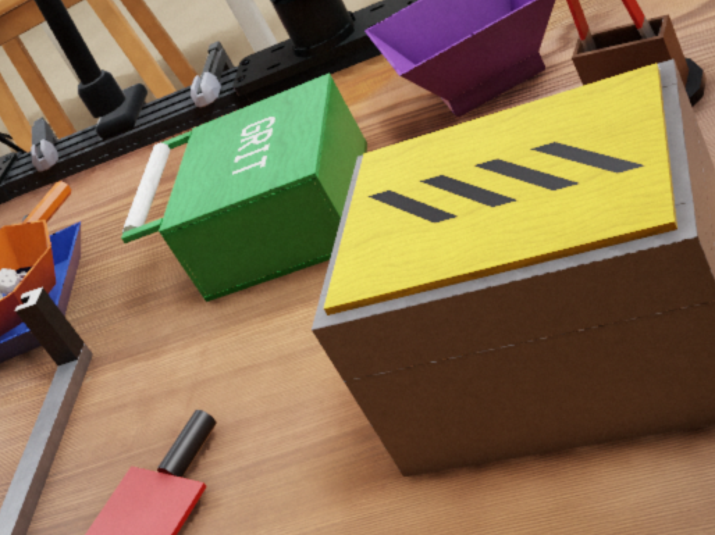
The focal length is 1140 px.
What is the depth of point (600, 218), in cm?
53.2
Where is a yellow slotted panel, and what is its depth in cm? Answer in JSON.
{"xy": [483, 167], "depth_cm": 61.5}
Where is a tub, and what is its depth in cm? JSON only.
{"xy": [664, 348], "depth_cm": 53.8}
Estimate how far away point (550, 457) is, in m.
0.595
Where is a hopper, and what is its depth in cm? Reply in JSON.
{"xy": [455, 35], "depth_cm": 96.2}
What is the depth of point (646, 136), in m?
0.567
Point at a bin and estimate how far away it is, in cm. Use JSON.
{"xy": [269, 161], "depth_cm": 85.2}
